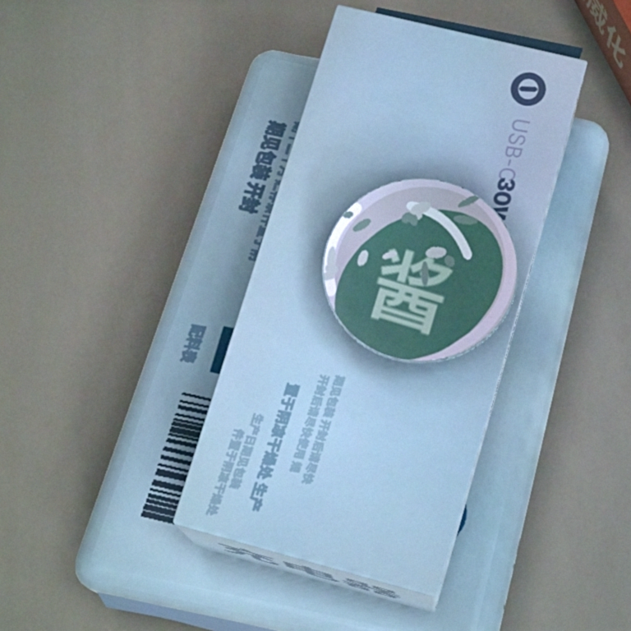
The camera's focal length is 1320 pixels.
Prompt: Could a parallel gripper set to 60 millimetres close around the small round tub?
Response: Yes

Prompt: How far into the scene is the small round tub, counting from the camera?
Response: Around 283 millimetres

